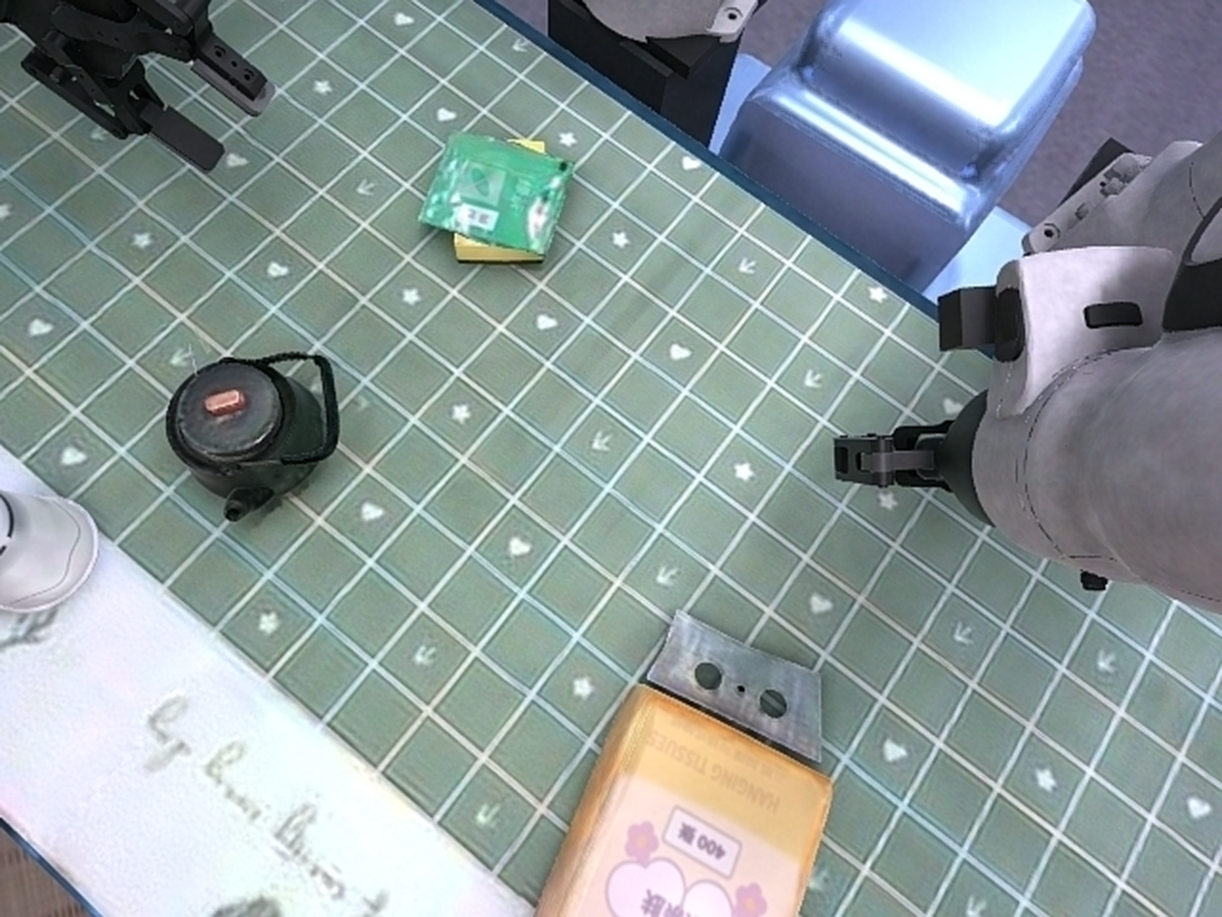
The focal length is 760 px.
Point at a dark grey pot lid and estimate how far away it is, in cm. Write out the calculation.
Location: (251, 402)
Opposite edges: (178, 409), (282, 409)
Span in pixels = 282 - 178 = 104 px
Actual span ≈ 6.3 cm
Depth = focal length × actual span / span in pixels = 760 × 6.3 / 104 = 46.0 cm
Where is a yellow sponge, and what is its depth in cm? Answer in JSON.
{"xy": [464, 245], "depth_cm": 58.3}
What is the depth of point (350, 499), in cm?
54.4
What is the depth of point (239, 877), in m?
0.468
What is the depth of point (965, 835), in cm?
51.0
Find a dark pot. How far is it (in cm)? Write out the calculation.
Location: (239, 480)
Opposite edges: (185, 463), (334, 380)
Span in pixels = √((334 - 185)² + (463 - 380)²) = 171 px
Actual span ≈ 10.5 cm
Depth = focal length × actual span / span in pixels = 760 × 10.5 / 171 = 46.7 cm
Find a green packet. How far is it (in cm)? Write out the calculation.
Location: (529, 190)
Opposite edges: (435, 172), (559, 213)
Span in pixels = √((559 - 435)² + (213 - 172)²) = 131 px
Actual span ≈ 10.4 cm
Depth = focal length × actual span / span in pixels = 760 × 10.4 / 131 = 60.3 cm
